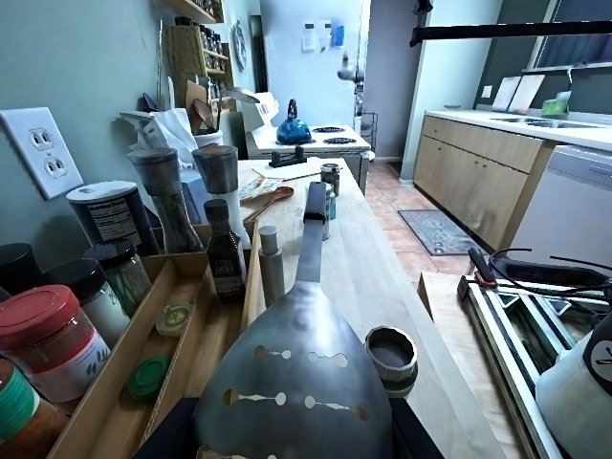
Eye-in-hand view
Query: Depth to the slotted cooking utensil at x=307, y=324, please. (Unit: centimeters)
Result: about 8.4cm
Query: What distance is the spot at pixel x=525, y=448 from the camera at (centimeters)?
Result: about 29.1cm
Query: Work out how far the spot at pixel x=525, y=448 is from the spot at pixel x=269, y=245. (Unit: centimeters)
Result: about 38.0cm
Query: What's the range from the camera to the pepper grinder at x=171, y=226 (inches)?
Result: about 15.6in
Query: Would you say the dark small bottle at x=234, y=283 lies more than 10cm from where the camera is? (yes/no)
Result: yes
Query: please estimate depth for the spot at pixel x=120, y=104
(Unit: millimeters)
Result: about 505mm
